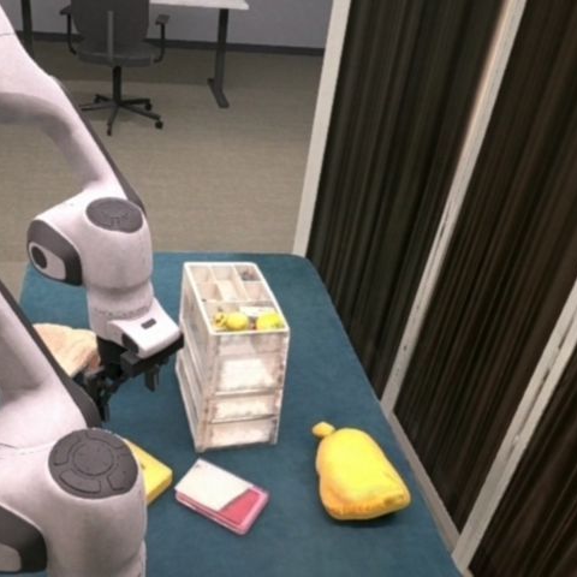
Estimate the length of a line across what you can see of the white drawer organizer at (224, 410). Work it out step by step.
Actual size ≈ 31.9 cm
Opposite edges: (225, 448), (239, 262)
Apparent size = √((239 − 225)² + (448 − 262)²) = 187 px
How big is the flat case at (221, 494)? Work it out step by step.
Actual size ≈ 12.9 cm
Opposite edges: (185, 475), (258, 515)
Apparent size = √((258 − 185)² + (515 − 475)²) = 83 px
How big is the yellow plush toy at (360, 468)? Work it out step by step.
Actual size ≈ 14.3 cm
Opposite edges: (355, 429), (368, 517)
Apparent size = √((368 − 355)² + (517 − 429)²) = 89 px
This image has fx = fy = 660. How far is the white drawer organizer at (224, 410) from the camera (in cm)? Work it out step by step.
Distance = focal length × actual size ÷ apparent size = 660 × 31.9 ÷ 187 = 112.6 cm
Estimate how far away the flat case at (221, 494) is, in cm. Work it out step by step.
Distance = focal length × actual size ÷ apparent size = 660 × 12.9 ÷ 83 = 102.6 cm
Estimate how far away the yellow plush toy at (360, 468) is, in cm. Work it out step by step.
Distance = focal length × actual size ÷ apparent size = 660 × 14.3 ÷ 89 = 106.0 cm
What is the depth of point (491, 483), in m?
1.645
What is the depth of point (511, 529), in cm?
159.7
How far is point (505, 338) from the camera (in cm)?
158.3
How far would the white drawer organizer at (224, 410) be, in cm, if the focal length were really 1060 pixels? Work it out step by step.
Distance = focal length × actual size ÷ apparent size = 1060 × 31.9 ÷ 187 = 180.8 cm
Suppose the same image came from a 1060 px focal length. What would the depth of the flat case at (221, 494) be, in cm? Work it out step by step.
Distance = focal length × actual size ÷ apparent size = 1060 × 12.9 ÷ 83 = 164.7 cm
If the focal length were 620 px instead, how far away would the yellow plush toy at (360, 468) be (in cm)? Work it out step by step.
Distance = focal length × actual size ÷ apparent size = 620 × 14.3 ÷ 89 = 99.6 cm
